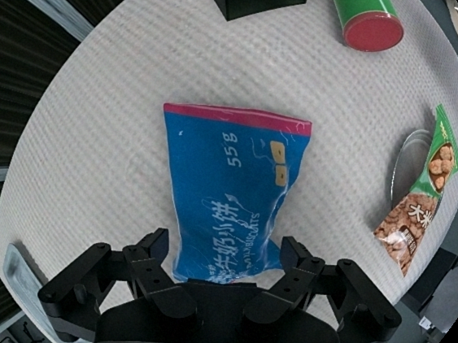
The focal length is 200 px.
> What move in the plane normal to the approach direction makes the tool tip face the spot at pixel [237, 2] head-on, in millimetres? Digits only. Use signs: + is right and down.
+15, -239
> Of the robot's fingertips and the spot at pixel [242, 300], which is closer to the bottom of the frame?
the spot at pixel [242, 300]
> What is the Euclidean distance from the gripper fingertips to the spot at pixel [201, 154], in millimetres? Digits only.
70
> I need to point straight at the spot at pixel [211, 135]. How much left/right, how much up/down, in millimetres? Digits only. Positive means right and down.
-11, -82
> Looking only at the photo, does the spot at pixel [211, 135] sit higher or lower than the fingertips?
higher
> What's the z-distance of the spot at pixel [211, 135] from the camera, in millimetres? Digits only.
150
